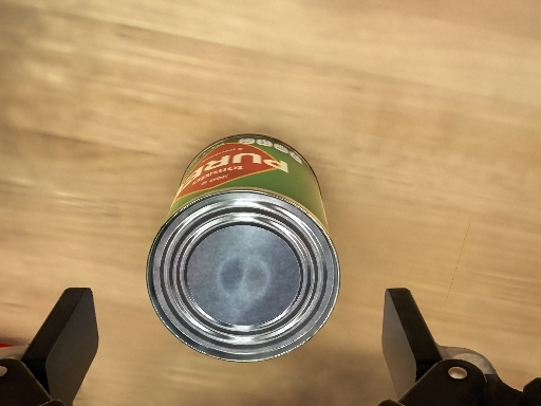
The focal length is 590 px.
Input: Which would the camera see as farther away: the surface at x=32, y=253 or the tin can located at x=263, y=248?
Output: the surface at x=32, y=253
Input: does the surface at x=325, y=102 exceed 50 cm in distance from the camera
Yes or no?
Output: no
Input: From the viewpoint of this shot, is the surface at x=5, y=370 under 30 cm away? Yes or no?
Output: yes
Input: The surface at x=376, y=371 and the surface at x=346, y=103: which is further from the camera?
Output: the surface at x=376, y=371
